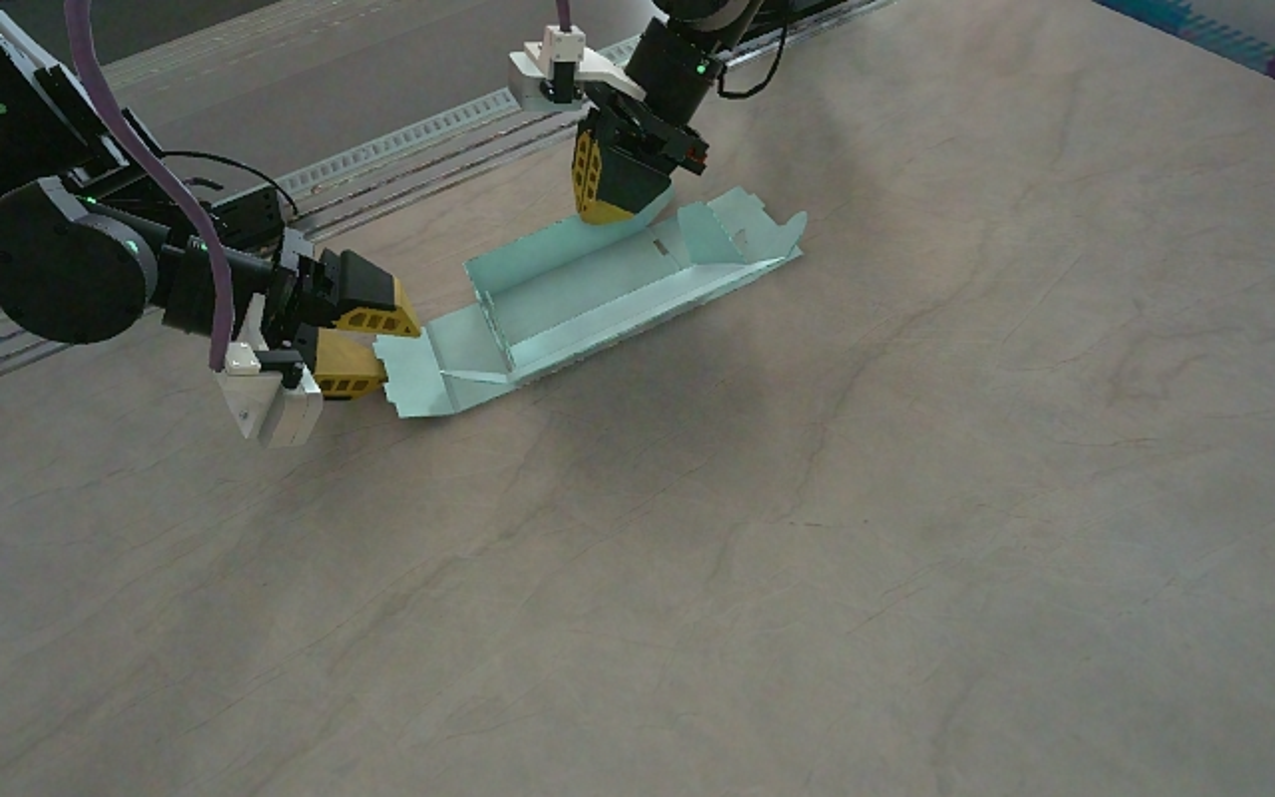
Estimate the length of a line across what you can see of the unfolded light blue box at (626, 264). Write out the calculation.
Actual span: about 31.5 cm
Edges: (386, 372), (764, 203)
Apparent span = sqrt((764 - 386)^2 + (372 - 203)^2) = 414 px
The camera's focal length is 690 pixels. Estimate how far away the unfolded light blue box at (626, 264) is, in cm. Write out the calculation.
Distance from the camera = focal length * actual span / apparent span = 690 * 31.5 / 414 = 52.5 cm
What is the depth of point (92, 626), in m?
0.43
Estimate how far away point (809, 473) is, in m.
0.41
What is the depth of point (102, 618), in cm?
43.1
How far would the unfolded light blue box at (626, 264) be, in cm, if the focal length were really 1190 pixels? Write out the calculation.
Distance from the camera = focal length * actual span / apparent span = 1190 * 31.5 / 414 = 90.5 cm
